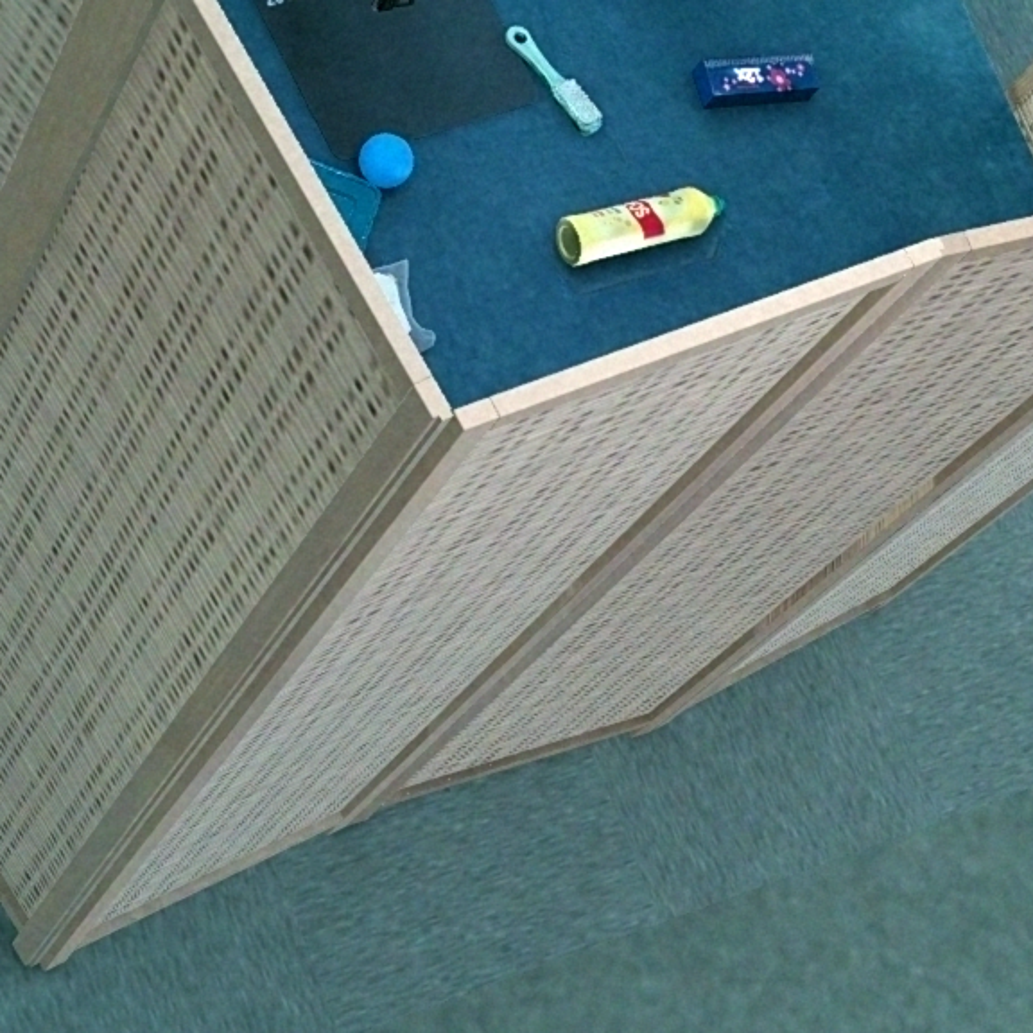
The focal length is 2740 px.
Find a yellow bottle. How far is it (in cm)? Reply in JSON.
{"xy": [659, 223], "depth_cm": 330.8}
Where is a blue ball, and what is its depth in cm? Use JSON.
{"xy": [375, 162], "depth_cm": 318.6}
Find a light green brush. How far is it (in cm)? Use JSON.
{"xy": [574, 103], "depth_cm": 336.6}
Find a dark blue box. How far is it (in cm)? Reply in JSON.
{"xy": [791, 78], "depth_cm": 349.9}
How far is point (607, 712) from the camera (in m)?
3.745
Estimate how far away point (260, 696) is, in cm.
256.6
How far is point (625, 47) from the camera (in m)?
3.457
